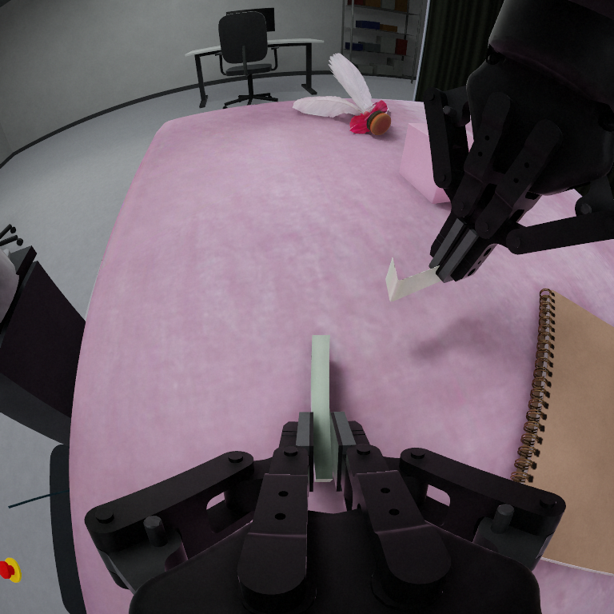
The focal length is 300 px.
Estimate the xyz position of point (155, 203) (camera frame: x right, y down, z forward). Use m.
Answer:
(-0.168, -0.115, 0.295)

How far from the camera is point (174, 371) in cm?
17.6

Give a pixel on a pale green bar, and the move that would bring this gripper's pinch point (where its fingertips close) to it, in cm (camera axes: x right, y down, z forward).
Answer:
(319,392), offset (-0.1, -1.8, 1.1)

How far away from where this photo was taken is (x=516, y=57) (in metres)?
0.074

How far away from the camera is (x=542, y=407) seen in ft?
0.475

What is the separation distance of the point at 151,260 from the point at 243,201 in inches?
4.30

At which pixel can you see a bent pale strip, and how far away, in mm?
[412, 281], 157 mm

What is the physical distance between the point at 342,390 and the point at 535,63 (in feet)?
0.625

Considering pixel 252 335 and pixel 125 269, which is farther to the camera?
pixel 125 269

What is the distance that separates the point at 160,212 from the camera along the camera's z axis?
0.929 feet

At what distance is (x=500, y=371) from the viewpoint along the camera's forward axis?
0.568ft

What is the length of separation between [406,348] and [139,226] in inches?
10.71

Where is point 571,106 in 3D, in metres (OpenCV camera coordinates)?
(0.110, -0.084, 0.071)

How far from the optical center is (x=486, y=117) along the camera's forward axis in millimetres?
103

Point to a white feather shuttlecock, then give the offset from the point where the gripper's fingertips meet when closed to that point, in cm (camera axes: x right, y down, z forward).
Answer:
(363, 113), offset (8.0, -35.9, 26.5)

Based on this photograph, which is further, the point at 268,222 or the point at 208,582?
the point at 268,222

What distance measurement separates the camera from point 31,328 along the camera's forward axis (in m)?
0.233

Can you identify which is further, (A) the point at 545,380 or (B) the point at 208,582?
(A) the point at 545,380

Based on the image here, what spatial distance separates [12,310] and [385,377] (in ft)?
1.165

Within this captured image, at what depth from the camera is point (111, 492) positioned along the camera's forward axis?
12.6 cm
